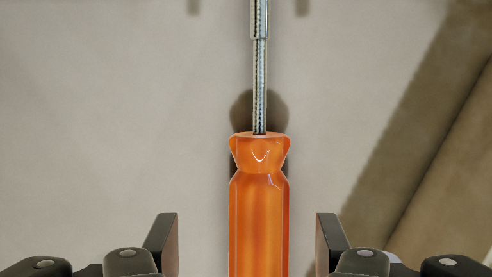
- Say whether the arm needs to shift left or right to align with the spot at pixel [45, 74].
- It's left for the spot at pixel [45, 74].
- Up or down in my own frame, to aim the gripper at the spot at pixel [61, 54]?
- In the end effector's frame, the vertical direction toward the spot at pixel [61, 54] is up.
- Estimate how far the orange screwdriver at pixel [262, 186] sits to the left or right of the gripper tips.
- Close to 0.3 inches to the right.
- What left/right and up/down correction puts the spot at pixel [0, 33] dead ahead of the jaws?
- About 4.9 inches to the left and 2.8 inches up.
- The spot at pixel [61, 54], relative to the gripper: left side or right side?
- That's left.
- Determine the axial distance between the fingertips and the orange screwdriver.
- 3.1 inches forward.
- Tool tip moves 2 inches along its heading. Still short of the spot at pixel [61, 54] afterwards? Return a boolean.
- true
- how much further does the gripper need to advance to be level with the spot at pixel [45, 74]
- Close to 4.3 inches.
